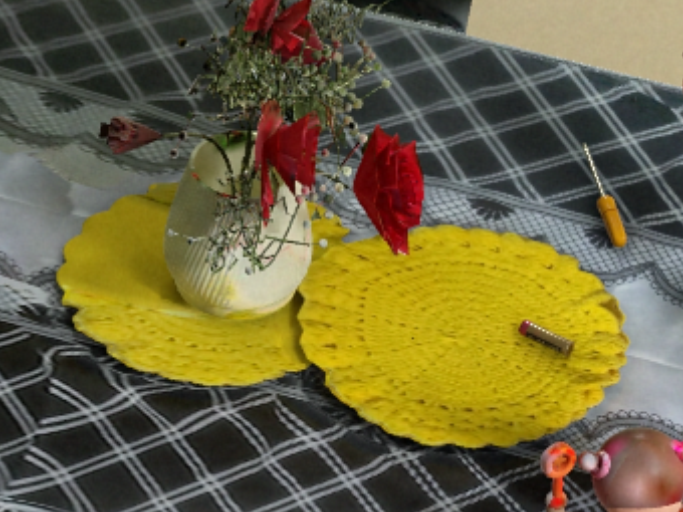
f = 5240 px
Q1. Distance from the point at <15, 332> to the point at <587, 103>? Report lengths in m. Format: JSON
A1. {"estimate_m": 0.61}

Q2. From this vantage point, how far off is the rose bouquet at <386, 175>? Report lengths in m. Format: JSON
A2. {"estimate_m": 4.37}

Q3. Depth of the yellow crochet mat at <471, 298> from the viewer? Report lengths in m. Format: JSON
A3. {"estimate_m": 4.52}

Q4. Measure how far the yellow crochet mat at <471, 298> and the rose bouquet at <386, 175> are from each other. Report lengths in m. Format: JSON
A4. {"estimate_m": 0.20}

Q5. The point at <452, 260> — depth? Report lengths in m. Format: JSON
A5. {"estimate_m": 4.55}

